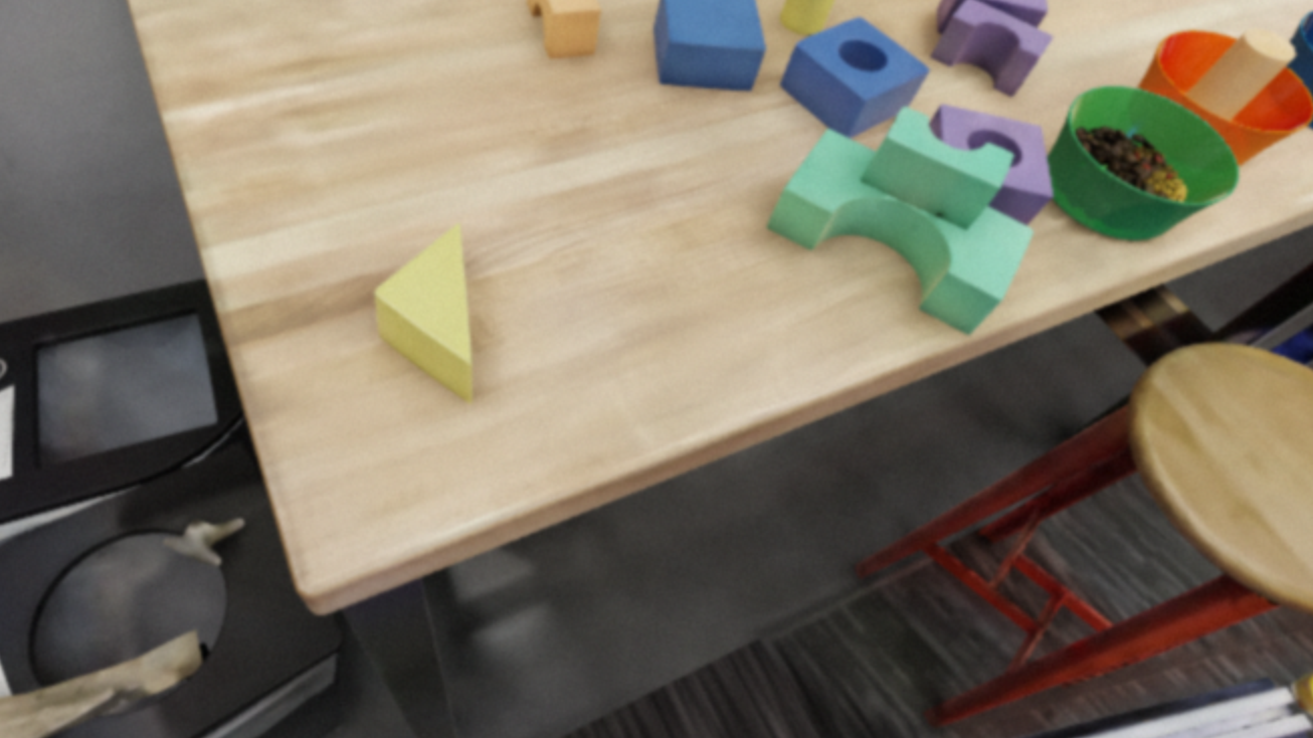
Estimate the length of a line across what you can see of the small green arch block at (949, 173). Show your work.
True size ≈ 7.5 cm
Edges: (882, 142), (995, 194)
Size in the image = √((995 - 882)² + (194 - 142)²) = 124 px
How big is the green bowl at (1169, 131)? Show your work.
True size ≈ 11.6 cm
Edges: (1059, 132), (1214, 202)
Size in the image = √((1214 - 1059)² + (202 - 132)²) = 170 px
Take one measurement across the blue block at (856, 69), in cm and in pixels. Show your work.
True size ≈ 8.5 cm
Edges: (818, 118), (884, 34)
Size in the image = √((884 - 818)² + (118 - 34)²) = 107 px
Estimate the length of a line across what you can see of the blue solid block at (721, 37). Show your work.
True size ≈ 8.9 cm
Edges: (653, 33), (763, 41)
Size in the image = √((763 - 653)² + (41 - 33)²) = 110 px
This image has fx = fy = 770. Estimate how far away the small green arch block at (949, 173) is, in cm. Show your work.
Depth = focal length · true size / size in the image = 770 · 7.5 / 124 = 46.6 cm
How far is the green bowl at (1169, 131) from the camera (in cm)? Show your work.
Depth = focal length · true size / size in the image = 770 · 11.6 / 170 = 52.5 cm
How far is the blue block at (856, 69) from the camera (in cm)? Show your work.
Depth = focal length · true size / size in the image = 770 · 8.5 / 107 = 61.2 cm
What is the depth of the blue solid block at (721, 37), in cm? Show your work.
Depth = focal length · true size / size in the image = 770 · 8.9 / 110 = 62.3 cm
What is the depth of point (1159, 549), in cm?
156.6
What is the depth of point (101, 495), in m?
0.871
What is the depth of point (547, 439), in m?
0.434
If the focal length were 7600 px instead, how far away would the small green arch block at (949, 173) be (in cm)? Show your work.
Depth = focal length · true size / size in the image = 7600 · 7.5 / 124 = 459.7 cm
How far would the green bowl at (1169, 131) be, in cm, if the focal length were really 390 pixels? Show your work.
Depth = focal length · true size / size in the image = 390 · 11.6 / 170 = 26.6 cm
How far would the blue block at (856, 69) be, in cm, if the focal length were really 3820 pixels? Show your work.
Depth = focal length · true size / size in the image = 3820 · 8.5 / 107 = 303.5 cm
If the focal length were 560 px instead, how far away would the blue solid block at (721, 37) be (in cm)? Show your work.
Depth = focal length · true size / size in the image = 560 · 8.9 / 110 = 45.3 cm
